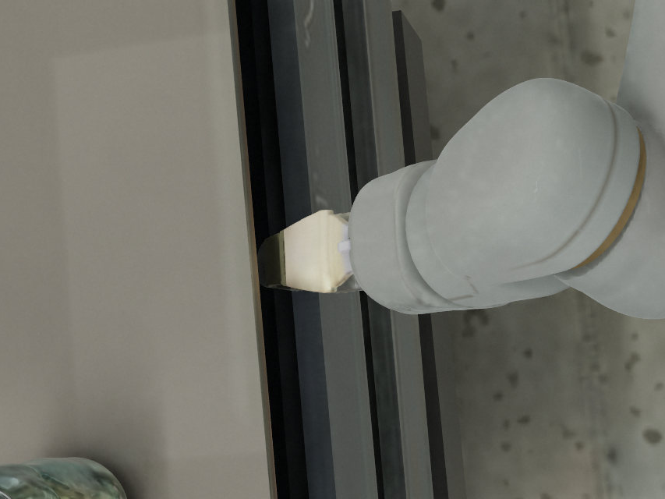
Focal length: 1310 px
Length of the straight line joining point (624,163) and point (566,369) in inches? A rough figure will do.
40 inches.

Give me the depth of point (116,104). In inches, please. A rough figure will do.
30 inches.

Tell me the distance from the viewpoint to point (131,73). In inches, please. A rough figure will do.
30 inches.

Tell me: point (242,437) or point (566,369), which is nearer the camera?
Point (242,437).

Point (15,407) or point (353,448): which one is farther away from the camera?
Point (353,448).

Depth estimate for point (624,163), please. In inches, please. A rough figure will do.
21 inches.

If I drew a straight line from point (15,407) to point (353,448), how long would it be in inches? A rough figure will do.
9 inches.

